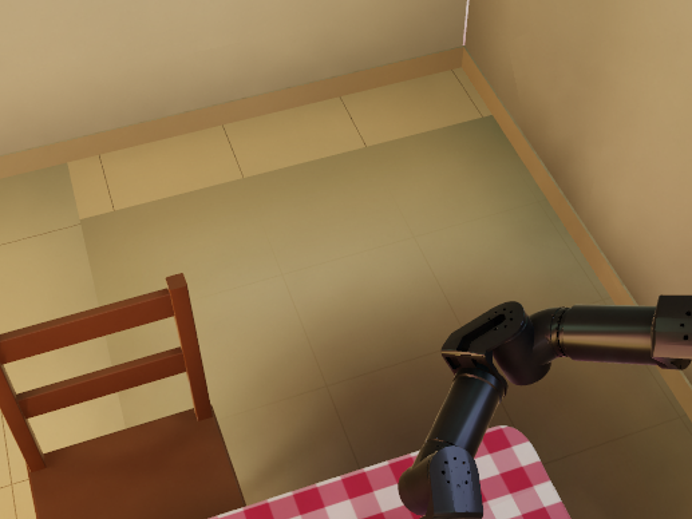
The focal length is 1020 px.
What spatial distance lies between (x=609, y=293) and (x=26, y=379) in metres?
1.76

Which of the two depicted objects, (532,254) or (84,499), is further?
(532,254)

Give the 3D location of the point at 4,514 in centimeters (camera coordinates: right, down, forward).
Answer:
(-89.5, 66.9, 264.3)

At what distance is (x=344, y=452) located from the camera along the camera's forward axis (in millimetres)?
2761

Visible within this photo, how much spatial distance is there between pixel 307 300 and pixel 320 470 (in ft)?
1.96

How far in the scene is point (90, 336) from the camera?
6.509 ft

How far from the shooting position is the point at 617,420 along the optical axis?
2.82m

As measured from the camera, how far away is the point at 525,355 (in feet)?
5.00

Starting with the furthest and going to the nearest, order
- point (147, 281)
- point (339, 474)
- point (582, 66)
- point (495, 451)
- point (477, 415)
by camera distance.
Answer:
point (147, 281)
point (582, 66)
point (339, 474)
point (495, 451)
point (477, 415)

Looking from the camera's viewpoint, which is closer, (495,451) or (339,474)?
(495,451)

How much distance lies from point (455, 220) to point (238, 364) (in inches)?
35.02

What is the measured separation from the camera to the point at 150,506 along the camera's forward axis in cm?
215.8

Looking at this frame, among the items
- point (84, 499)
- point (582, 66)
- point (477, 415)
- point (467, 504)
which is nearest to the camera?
point (467, 504)

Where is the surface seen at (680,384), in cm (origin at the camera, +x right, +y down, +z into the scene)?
(93.0, 34.8, 283.1)

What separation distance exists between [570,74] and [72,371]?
67.27 inches

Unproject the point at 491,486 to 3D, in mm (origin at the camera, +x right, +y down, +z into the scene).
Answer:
(264, 410, 1832)

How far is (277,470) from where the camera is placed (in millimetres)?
2726

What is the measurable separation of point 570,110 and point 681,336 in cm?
186.3

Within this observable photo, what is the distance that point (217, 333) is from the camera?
3.04 m

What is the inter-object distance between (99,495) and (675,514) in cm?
146.5

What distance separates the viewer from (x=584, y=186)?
10.306ft

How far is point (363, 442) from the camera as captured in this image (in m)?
2.78

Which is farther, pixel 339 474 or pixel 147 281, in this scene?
pixel 147 281
